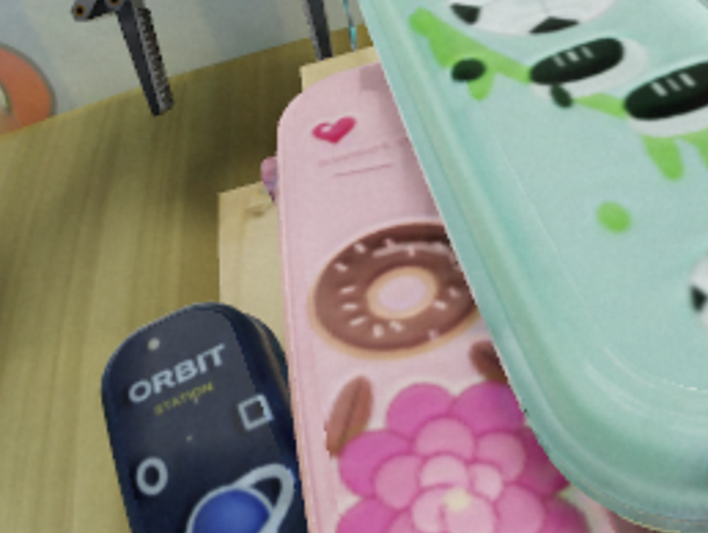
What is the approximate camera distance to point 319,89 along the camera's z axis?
253 mm

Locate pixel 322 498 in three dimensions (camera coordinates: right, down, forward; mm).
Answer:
(-9, 51, 162)

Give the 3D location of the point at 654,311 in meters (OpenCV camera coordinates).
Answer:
(0.040, 0.007, 0.096)

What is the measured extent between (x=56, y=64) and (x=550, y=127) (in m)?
0.570

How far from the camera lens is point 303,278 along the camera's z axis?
0.200 meters

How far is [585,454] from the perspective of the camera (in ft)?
0.336

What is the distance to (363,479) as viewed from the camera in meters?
0.159

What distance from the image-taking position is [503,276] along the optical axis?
0.384ft

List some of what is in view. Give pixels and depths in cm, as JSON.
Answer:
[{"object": "mint green pencil case", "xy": [533, 61], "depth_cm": 13.8}]

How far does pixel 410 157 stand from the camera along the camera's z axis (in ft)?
0.717

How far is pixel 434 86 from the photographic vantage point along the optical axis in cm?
14.5

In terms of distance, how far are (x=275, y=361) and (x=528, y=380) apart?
17.3cm

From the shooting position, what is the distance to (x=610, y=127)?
0.396ft
